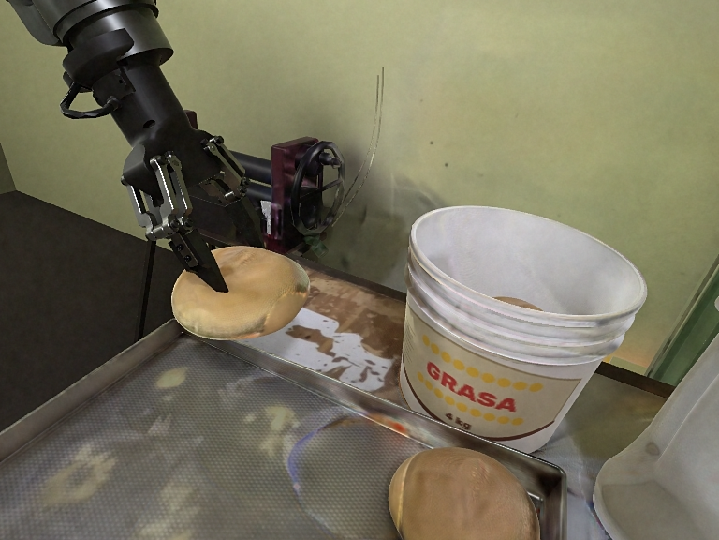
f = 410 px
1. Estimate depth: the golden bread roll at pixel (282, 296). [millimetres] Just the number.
350
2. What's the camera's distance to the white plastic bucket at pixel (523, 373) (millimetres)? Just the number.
337
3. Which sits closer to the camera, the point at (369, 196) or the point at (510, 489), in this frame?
point at (510, 489)
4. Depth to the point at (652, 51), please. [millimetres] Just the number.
1178
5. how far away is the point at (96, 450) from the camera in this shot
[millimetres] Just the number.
373
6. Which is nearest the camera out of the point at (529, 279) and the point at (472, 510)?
point at (472, 510)
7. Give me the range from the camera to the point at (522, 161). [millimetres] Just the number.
1457
